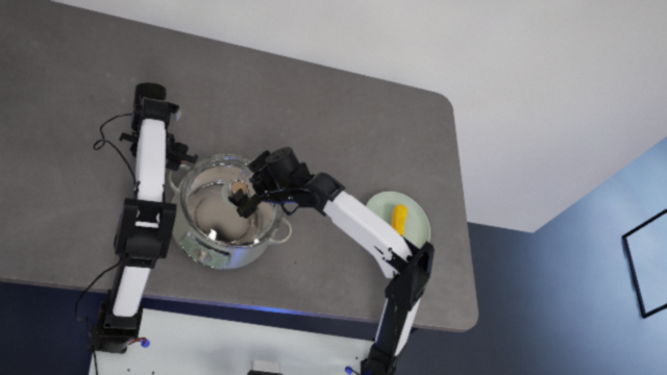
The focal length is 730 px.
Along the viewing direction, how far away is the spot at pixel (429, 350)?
8.9 ft

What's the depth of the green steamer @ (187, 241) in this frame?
5.3 ft

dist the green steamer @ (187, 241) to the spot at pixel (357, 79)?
2.7 ft

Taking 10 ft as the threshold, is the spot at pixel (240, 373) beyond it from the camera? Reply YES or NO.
NO

